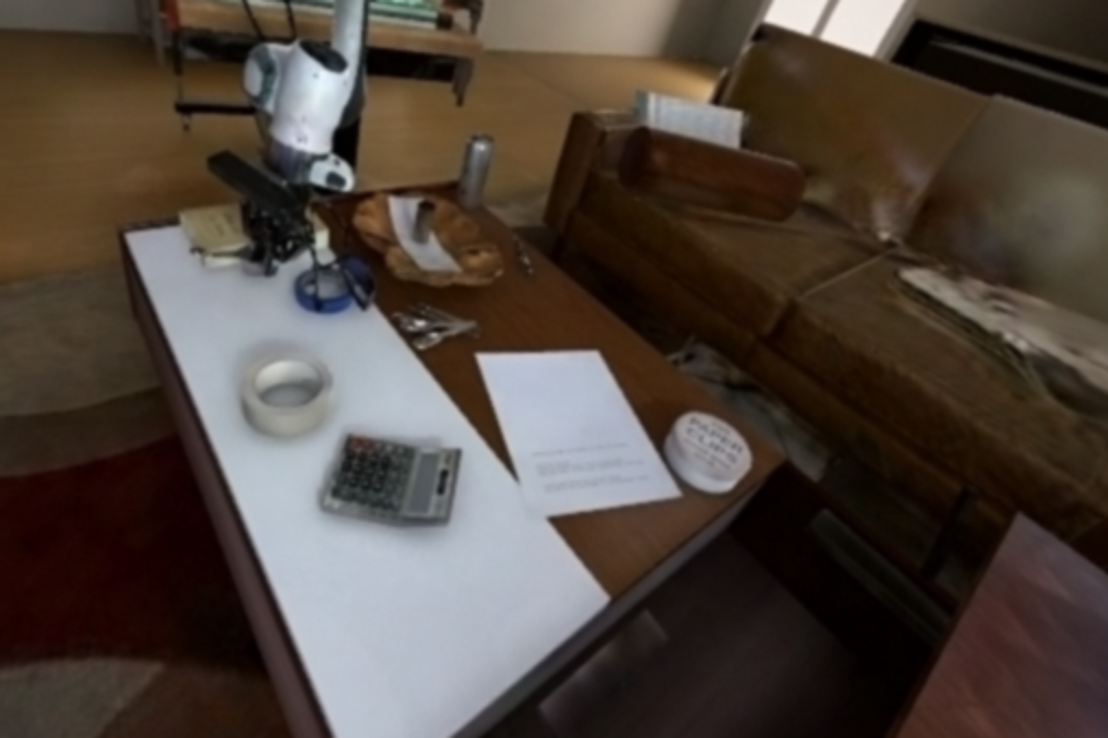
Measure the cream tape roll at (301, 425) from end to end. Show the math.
Actual size ~ 10.5 cm
Endpoints: (241, 395), (332, 395)
Size in pixels = 332 - 241 = 91 px
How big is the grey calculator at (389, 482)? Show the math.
Actual size ~ 14.2 cm
Endpoints: (331, 474), (454, 492)
Size in pixels = sqrt((454 - 331)**2 + (492 - 474)**2) = 124 px
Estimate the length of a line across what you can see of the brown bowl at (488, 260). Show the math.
Actual size ~ 23.9 cm
Endpoints: (363, 238), (489, 238)
Size in pixels = 489 - 363 = 126 px
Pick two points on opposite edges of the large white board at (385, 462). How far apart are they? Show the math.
Actual size ~ 29.3 cm
Endpoints: (242, 522), (472, 426)
Size in pixels = sqrt((472 - 242)**2 + (522 - 426)**2) = 249 px
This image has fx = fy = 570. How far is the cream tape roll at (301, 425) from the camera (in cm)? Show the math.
Depth = focal length * actual size / size in pixels = 570 * 10.5 / 91 = 65.8 cm
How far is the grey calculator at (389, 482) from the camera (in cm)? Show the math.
Depth = focal length * actual size / size in pixels = 570 * 14.2 / 124 = 65.3 cm
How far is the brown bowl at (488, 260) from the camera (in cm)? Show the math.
Depth = focal length * actual size / size in pixels = 570 * 23.9 / 126 = 108.1 cm
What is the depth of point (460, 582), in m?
0.59
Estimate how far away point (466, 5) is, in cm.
128.2
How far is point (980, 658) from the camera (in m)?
0.48
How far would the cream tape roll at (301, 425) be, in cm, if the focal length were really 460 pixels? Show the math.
Depth = focal length * actual size / size in pixels = 460 * 10.5 / 91 = 53.1 cm
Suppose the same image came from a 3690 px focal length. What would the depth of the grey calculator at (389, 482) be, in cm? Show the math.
Depth = focal length * actual size / size in pixels = 3690 * 14.2 / 124 = 422.6 cm
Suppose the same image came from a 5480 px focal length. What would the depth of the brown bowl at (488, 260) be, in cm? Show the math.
Depth = focal length * actual size / size in pixels = 5480 * 23.9 / 126 = 1039.5 cm
